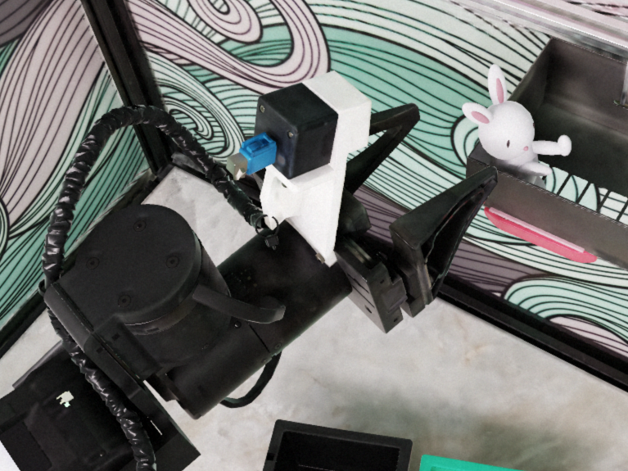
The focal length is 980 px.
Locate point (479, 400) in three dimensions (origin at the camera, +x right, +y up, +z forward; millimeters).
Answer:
(154, -154, 908)

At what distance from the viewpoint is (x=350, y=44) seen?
83.8cm

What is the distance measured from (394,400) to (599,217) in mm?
409

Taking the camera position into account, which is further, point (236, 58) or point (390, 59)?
point (236, 58)

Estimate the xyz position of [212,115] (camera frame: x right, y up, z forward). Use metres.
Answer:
(-0.111, 0.130, 1.069)

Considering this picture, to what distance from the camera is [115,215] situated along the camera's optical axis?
45.0 cm

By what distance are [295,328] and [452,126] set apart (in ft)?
1.265

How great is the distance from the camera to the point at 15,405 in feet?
1.597

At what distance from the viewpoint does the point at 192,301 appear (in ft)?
1.427

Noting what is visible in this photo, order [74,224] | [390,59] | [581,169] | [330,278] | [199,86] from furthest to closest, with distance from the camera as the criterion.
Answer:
[74,224] > [199,86] > [390,59] > [581,169] > [330,278]

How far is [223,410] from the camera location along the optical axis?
0.935 m

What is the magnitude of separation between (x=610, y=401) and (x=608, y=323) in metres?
0.075

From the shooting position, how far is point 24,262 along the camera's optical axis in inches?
42.10

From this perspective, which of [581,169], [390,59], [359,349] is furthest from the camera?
[359,349]

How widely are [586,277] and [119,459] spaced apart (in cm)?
54.4

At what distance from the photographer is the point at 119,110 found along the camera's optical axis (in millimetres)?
468

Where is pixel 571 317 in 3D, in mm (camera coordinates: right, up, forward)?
(249, -79, 944)

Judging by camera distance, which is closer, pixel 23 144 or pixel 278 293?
pixel 278 293

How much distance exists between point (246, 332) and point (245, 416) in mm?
453

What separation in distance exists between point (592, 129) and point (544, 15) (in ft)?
0.273

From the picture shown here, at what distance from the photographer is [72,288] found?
43.4 cm

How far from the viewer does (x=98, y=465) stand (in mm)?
464

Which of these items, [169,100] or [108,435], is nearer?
[108,435]
